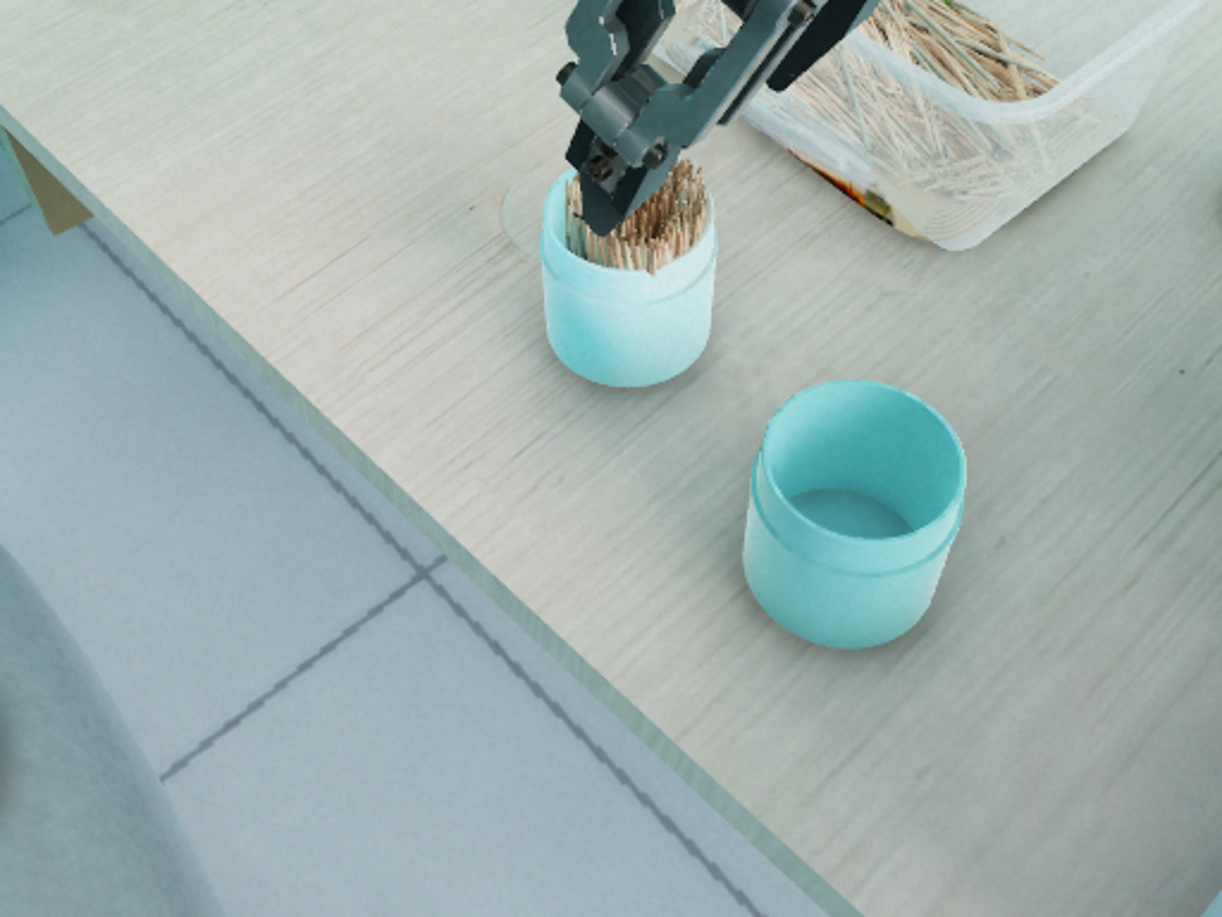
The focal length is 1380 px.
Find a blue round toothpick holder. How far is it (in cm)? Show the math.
Pixel: (590, 330)
Opposite edges: (541, 272), (713, 288)
Apparent size = sqrt((713 - 541)^2 + (288 - 272)^2) = 173 px
Actual size ≈ 5.0 cm
Depth = focal length * actual size / apparent size = 1380 * 5.0 / 173 = 39.9 cm
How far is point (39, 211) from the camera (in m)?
0.906
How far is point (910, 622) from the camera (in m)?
0.360
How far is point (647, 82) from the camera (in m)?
0.290
